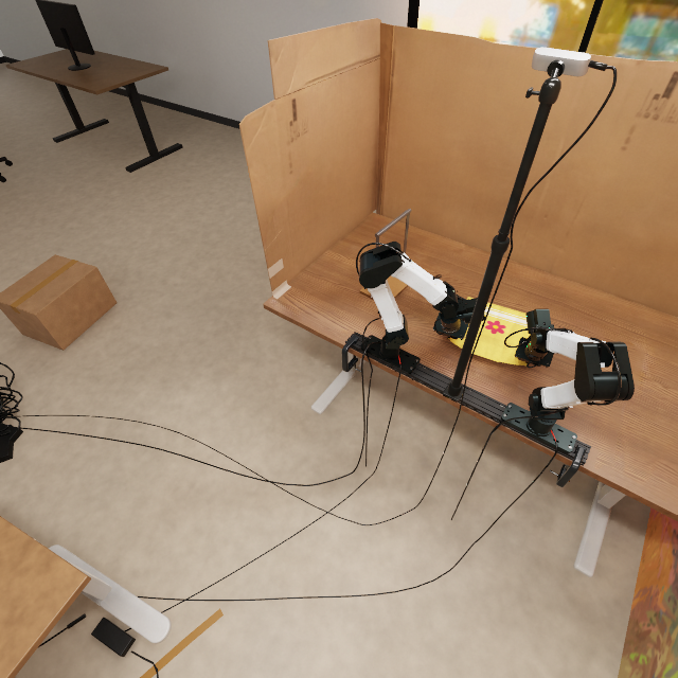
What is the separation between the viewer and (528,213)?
64.69 inches

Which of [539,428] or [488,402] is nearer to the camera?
[539,428]

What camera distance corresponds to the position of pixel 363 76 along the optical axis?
160.5 centimetres

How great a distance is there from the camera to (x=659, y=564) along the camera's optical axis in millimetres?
1510

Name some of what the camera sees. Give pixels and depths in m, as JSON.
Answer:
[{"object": "power brick", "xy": [117, 640], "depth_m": 1.509}]

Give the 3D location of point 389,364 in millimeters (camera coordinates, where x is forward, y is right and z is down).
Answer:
(1414, 169, 87)

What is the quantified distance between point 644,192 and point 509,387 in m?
0.78

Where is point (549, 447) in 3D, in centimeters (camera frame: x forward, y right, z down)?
(120.4, 60.2, 31.1)

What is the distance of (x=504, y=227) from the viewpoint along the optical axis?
871 mm

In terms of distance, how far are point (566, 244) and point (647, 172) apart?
345 millimetres

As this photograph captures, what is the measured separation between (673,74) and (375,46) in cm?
97.2

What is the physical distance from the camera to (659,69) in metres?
1.19

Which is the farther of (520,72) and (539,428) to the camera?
(520,72)

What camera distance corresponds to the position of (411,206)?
1.93 metres

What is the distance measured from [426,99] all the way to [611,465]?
4.639 feet

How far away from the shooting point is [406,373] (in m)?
1.39

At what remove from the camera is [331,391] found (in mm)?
2217

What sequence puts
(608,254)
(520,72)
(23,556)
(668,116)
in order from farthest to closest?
(608,254) > (520,72) > (668,116) > (23,556)
